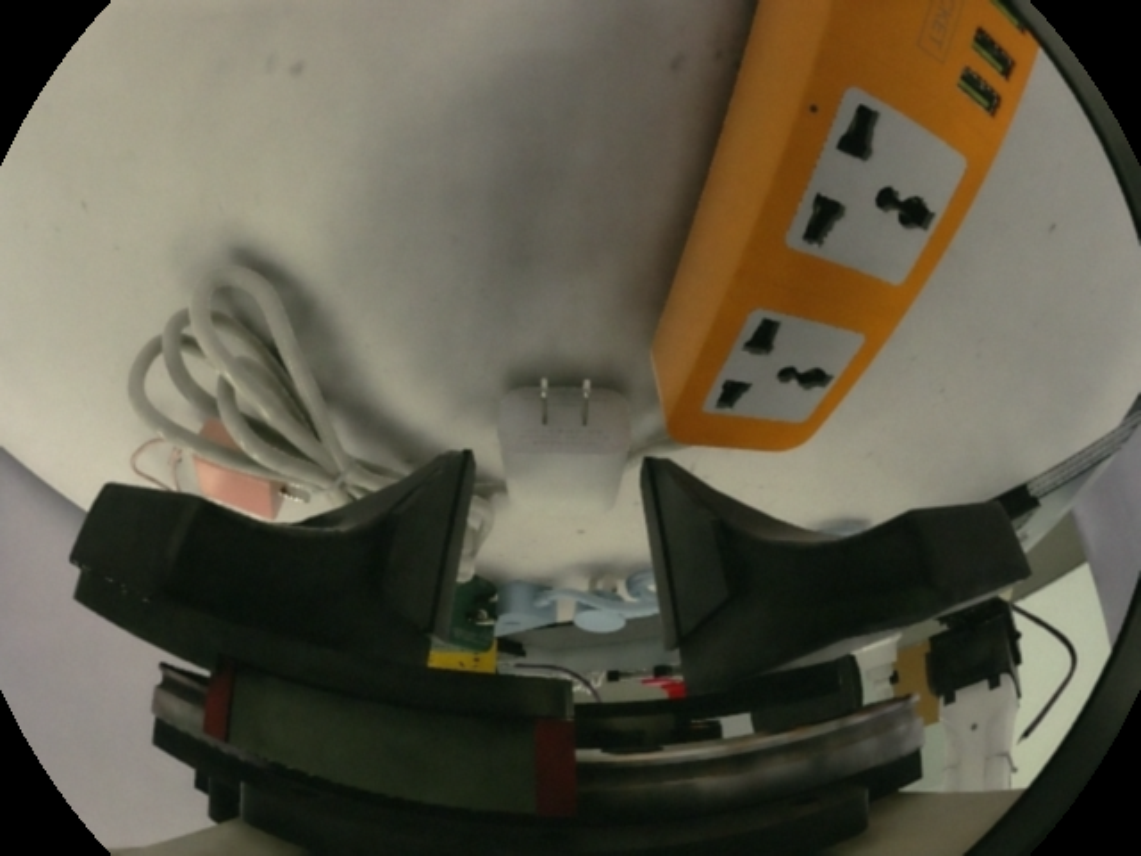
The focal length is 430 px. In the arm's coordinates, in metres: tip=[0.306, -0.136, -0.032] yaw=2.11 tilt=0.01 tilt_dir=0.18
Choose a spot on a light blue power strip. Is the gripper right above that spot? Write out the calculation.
Light blue power strip: pixel (526, 598)
Where the gripper would land: (558, 405)
Error right in the picture ≈ -0.021 m
Error up in the picture ≈ -0.201 m
Picture right, in the arm's axes = (cos(yaw), sin(yaw)) = (cos(2.11), sin(2.11)) = (-0.513, 0.858)
Picture up, in the arm's axes = (-sin(yaw), cos(yaw)) = (-0.858, -0.513)
Move = error right × picture right + error up × picture up = -0.021 × (-0.513, 0.858) + (-0.201) × (-0.858, -0.513) = (0.183, 0.085) m
Target = tip + move = (0.306, -0.136) + (0.183, 0.085) = (0.489, -0.051) m
Distance to move = √(0.183² + 0.085²) = 0.202 m
Lined up (within 0.02 m)? 0.202 ≥ 0.02, so no
